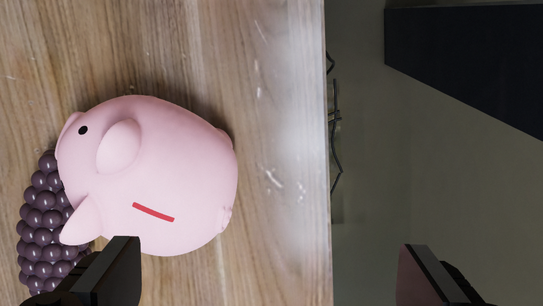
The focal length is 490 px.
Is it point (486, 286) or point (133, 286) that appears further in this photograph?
point (486, 286)

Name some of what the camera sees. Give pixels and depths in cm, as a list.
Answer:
- pink piggy bank (146, 194): 34.6 cm

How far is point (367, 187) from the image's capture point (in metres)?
1.389

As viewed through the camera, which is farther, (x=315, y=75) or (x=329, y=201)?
(x=329, y=201)

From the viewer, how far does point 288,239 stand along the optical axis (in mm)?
481

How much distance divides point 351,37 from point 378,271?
27.04 inches

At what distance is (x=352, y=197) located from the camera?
139.7 centimetres

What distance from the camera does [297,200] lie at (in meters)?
0.470

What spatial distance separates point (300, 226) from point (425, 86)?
94.7 cm

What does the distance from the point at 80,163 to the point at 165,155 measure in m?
0.061

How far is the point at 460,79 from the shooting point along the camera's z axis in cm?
74.6

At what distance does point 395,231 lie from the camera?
142.5cm

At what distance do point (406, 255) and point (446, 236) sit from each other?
54.50 inches

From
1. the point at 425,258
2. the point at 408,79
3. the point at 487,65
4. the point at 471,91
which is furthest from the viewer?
the point at 408,79

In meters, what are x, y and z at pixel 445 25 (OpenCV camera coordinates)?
(0.283, -0.207, 0.798)

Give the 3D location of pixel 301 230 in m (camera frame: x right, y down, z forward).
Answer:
(0.029, 0.075, 0.479)

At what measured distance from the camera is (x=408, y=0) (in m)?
1.249

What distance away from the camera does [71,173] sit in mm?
354
